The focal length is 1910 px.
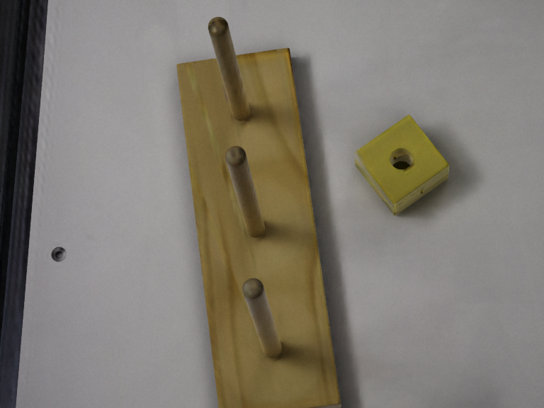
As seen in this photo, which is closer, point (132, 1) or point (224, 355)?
point (224, 355)

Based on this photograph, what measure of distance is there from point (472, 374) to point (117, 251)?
0.278 m

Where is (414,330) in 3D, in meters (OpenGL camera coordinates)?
(0.104, -0.092, -1.391)

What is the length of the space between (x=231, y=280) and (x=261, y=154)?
0.325 ft

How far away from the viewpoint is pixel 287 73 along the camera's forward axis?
1.439 metres

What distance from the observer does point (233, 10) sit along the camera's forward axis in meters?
1.479

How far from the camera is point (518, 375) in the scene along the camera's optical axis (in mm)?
1376

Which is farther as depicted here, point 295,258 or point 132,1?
point 132,1

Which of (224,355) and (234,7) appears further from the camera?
(234,7)

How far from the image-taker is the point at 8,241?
1453mm

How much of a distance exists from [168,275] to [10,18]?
0.817 ft

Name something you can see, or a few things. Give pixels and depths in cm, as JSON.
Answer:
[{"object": "wooden stand", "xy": [270, 275], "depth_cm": 139.1}, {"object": "yellow block", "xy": [377, 169], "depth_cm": 139.9}]

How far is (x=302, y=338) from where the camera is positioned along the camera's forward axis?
4.511 feet

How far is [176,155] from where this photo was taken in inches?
56.89

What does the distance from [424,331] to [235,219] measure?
161 millimetres

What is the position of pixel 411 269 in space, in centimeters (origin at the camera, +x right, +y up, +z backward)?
(10.2, -4.8, -140.5)

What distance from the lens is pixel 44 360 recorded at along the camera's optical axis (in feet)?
4.602

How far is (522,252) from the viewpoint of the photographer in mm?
1404
